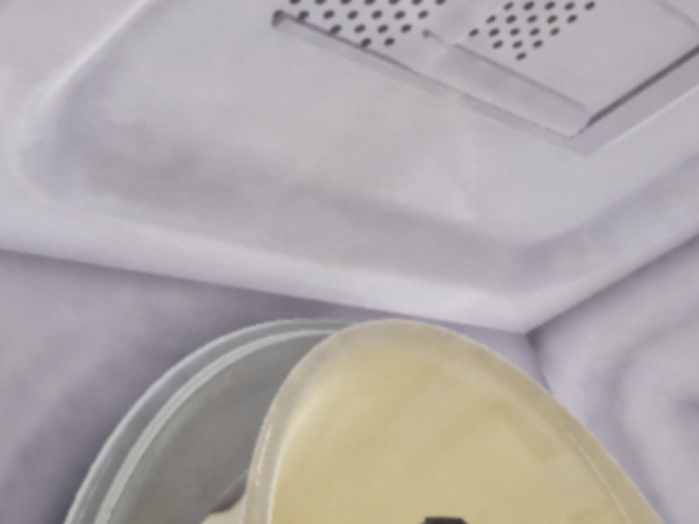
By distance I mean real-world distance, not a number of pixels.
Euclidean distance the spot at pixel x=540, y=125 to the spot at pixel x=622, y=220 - 7.7 cm.
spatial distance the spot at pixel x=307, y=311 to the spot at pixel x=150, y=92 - 9.7 cm.
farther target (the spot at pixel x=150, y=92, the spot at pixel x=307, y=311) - The spot at pixel x=307, y=311.
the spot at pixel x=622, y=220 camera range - 33.5 cm.
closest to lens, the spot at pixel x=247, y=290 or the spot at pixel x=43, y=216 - The spot at pixel x=43, y=216.
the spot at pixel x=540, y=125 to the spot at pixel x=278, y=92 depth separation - 4.8 cm.
